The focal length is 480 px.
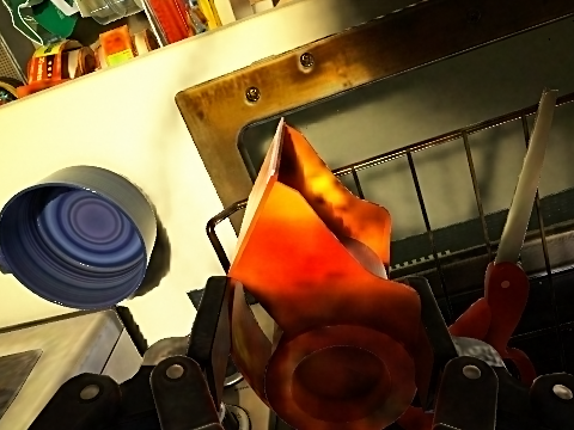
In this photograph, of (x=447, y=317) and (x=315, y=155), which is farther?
(x=447, y=317)

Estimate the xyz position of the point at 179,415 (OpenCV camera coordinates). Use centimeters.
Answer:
(-2.3, 4.3, 10.3)

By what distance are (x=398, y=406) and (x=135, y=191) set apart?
0.278 m

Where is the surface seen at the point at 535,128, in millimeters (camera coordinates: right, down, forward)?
(110, -38, 209)

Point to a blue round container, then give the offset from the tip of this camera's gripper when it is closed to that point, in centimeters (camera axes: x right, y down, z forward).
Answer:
(83, 264), offset (-18.3, 1.6, 24.6)

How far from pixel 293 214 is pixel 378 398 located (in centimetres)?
7.0

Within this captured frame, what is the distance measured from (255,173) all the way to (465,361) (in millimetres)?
212

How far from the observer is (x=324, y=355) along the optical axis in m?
0.151

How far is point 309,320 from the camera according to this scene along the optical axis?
5.32 inches

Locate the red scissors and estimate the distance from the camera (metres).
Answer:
(505, 301), 0.242 metres

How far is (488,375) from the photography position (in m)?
0.111

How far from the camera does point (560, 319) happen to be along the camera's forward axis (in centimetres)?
34.9

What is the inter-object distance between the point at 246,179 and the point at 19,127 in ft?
0.617

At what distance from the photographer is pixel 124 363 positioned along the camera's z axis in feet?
1.319

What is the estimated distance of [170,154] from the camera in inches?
14.47

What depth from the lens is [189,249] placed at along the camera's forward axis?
40.6 centimetres

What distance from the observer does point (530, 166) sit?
21.6 centimetres

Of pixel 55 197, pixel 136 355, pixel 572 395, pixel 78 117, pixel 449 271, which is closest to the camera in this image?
pixel 572 395

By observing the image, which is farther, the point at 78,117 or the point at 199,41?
the point at 78,117
